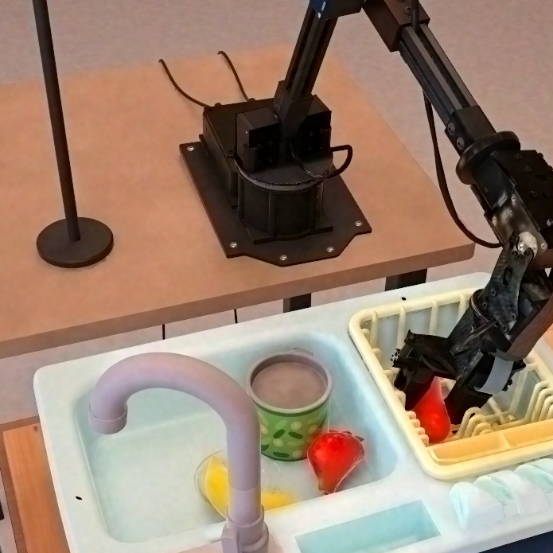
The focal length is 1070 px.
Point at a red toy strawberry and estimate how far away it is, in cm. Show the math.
Pixel: (338, 446)
Opposite edges: (315, 476), (351, 433)
Apparent span = sqrt((351 - 315)^2 + (476 - 433)^2) = 56 px
Real span ≈ 4.1 cm
Depth = focal length * real span / apparent span = 1070 * 4.1 / 56 = 78.3 cm
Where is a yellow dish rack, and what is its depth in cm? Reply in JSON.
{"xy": [511, 436], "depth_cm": 77.3}
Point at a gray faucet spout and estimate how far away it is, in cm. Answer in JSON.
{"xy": [203, 379], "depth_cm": 54.7}
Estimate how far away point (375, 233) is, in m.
1.118
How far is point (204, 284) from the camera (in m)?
1.043
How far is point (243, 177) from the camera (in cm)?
105.5
